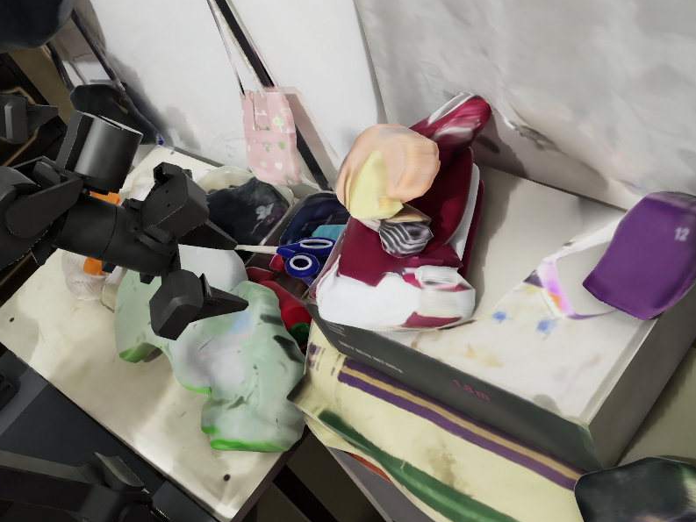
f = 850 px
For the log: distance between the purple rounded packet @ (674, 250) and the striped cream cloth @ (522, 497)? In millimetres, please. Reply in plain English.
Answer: ~270 mm
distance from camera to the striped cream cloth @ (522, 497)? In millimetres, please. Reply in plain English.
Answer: Estimated at 819 mm.
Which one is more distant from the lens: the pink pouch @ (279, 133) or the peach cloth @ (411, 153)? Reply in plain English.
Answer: I think the pink pouch.
